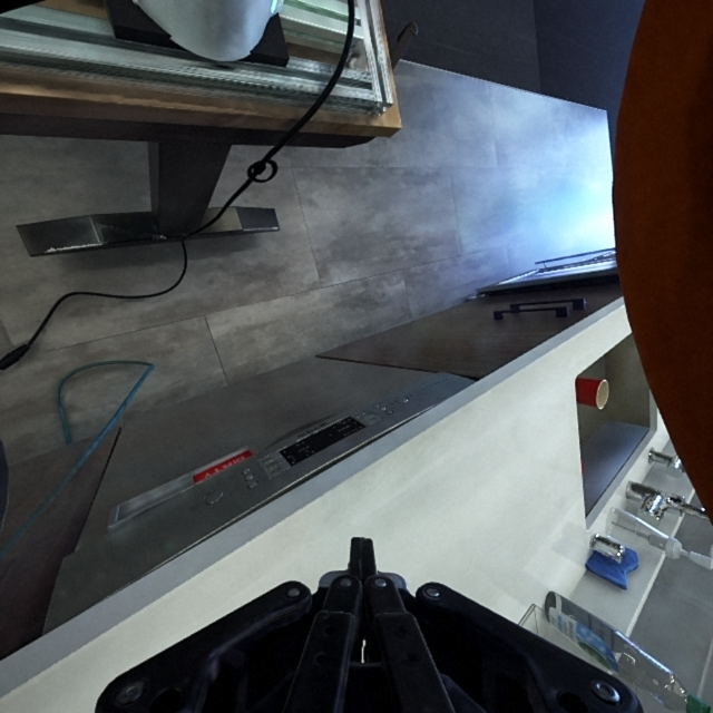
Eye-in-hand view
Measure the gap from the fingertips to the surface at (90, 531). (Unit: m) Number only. 0.400
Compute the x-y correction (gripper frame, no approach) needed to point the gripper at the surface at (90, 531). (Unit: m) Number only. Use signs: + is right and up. (-0.322, -0.077)
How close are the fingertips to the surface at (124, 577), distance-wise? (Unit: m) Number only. 0.269
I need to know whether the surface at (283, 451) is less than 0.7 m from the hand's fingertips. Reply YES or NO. YES
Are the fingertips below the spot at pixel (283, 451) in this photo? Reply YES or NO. YES
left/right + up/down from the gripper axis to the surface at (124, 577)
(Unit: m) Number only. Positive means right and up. (-0.216, -0.082)
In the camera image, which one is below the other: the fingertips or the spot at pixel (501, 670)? the spot at pixel (501, 670)
